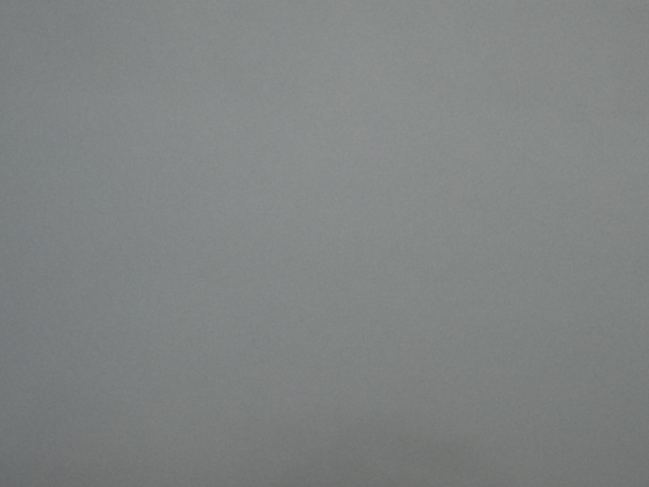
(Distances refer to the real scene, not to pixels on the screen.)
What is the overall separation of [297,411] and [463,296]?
0.133 ft

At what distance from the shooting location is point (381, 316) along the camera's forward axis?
140 millimetres

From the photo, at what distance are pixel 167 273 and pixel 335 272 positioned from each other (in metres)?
0.033

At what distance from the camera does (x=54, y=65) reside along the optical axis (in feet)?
0.452

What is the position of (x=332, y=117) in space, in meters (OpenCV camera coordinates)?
(0.001, -0.024, 0.136)

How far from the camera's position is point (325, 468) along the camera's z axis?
143 millimetres

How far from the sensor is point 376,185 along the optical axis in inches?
5.40

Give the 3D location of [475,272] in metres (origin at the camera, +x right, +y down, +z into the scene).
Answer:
(0.030, 0.006, 0.138)

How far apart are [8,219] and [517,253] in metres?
0.101

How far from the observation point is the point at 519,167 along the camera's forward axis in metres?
0.135

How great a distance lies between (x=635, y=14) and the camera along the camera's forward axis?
0.132 metres

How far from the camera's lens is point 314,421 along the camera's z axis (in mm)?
142

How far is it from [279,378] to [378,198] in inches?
1.63

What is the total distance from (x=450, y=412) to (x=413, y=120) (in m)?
0.059

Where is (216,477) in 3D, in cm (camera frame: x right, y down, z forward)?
(-2.2, 4.8, 14.5)

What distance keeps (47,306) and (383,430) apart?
7.2cm

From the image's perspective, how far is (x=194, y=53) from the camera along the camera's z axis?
0.136m

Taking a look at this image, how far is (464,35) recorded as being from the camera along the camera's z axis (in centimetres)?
13.3
